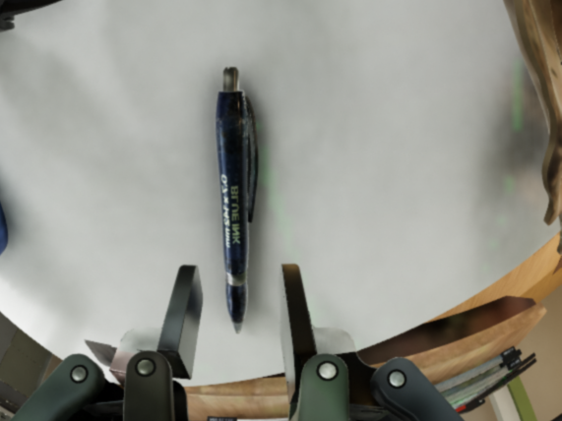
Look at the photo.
Which of the point at column 85, row 104 and the blue pen at column 236, row 248 sits nearer to my fingertips?
Answer: blue pen at column 236, row 248
What's the approach-axis offset to the point at column 315, row 42 from the fingertips in cm? Leave out the unit.
Answer: 2.2
If we only count the gripper's forward direction, how far is the point at column 333, row 26 from the fingertips in cm? Leave out the unit.
Answer: 2.2
